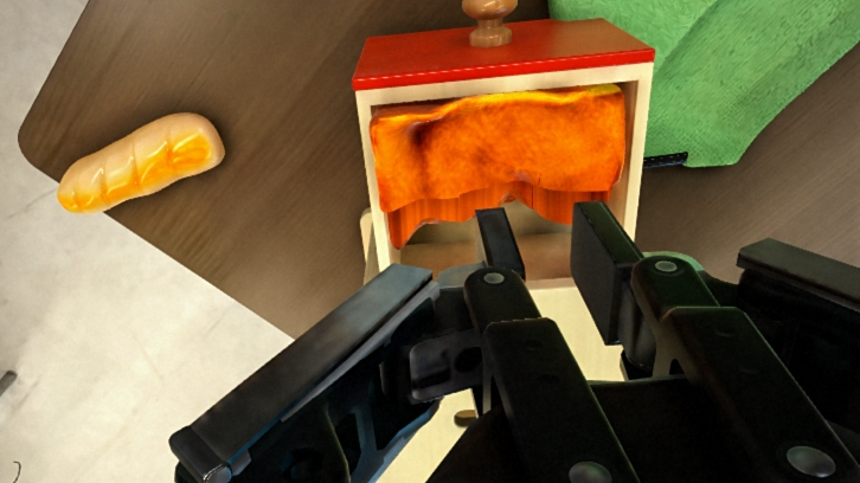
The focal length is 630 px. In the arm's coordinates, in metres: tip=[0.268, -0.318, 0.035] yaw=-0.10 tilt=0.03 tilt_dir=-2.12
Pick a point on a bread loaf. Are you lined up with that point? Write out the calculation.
Bread loaf: pixel (142, 168)
Spot straight below the gripper: (498, 131)
Error right in the image ≈ -0.181 m
Error up in the image ≈ -0.029 m
Image right, in the arm's axes = (cos(yaw), sin(yaw)) = (cos(-0.10), sin(-0.10)) = (0.995, -0.100)
Image up, in the arm's axes = (-sin(yaw), cos(yaw)) = (0.100, 0.995)
Move = error right × image right + error up × image up = -0.181 × (0.995, -0.100) + (-0.029) × (0.100, 0.995) = (-0.183, -0.011) m
New position = tip + move = (0.268, -0.318) + (-0.183, -0.011) = (0.085, -0.329) m
Length of the move = √((-0.183)² + (-0.011)²) = 0.183 m
Lined up (within 0.02 m)? 0.183 ≥ 0.02, so no
